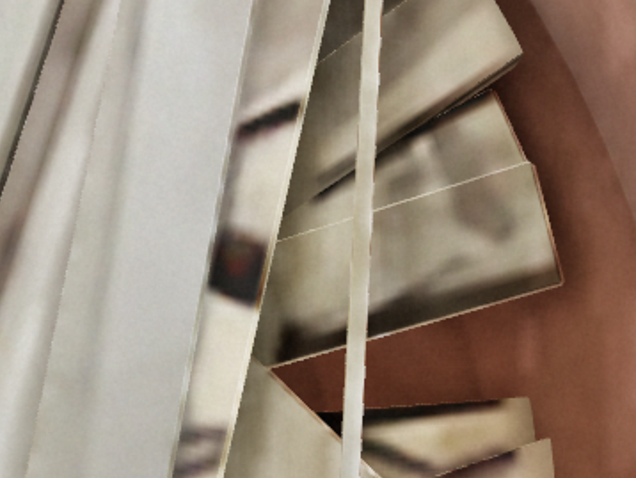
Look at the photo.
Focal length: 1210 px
Query: the camera and the surface at (556, 416) less than 40 centimetres apart?
A: Yes
B: No
Result: A
Query: Give the depth of the surface at (530, 297) relative to the camera.
A: 19.6 centimetres
B: 4.7 centimetres
C: 2.3 centimetres
D: 9.6 centimetres
Result: A
Query: the surface at (585, 143) further than 43 centimetres from cam
A: No
B: Yes
Result: A
Query: Estimate the real-world distance between the surface at (530, 54) and the surface at (448, 299).
A: 6.4 centimetres
B: 2.5 centimetres
C: 10.2 centimetres
D: 4.0 centimetres
Result: D
Query: Say how far the surface at (555, 279) is from the surface at (585, 143).
A: 2.1 centimetres
B: 4.3 centimetres
Result: A
Query: What distance is the surface at (530, 54) from the camera at?
A: 34.3 centimetres
B: 18.8 centimetres
C: 10.3 centimetres
D: 62.6 centimetres
Result: B
